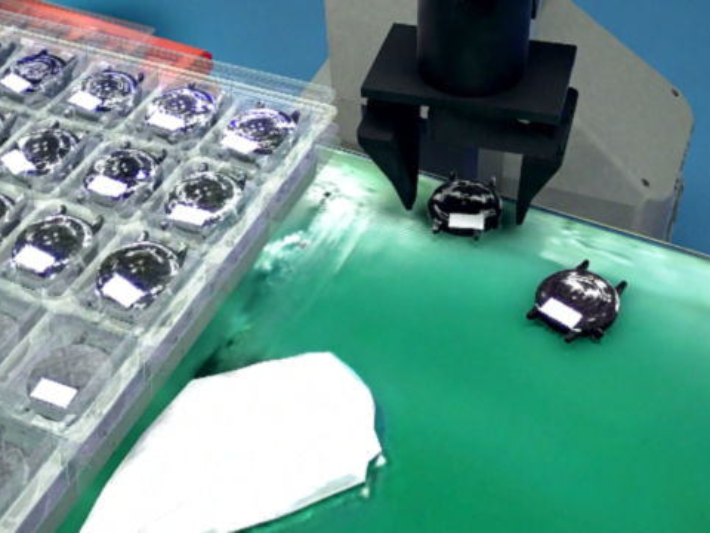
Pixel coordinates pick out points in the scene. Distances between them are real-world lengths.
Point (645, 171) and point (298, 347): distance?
Approx. 0.699 m
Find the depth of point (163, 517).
Approx. 0.445 m
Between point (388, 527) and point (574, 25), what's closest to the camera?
Point (388, 527)
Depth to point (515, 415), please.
Approx. 0.486 m
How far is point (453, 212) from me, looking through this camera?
Approx. 0.575 m
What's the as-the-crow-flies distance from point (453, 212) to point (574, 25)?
Approx. 0.681 m
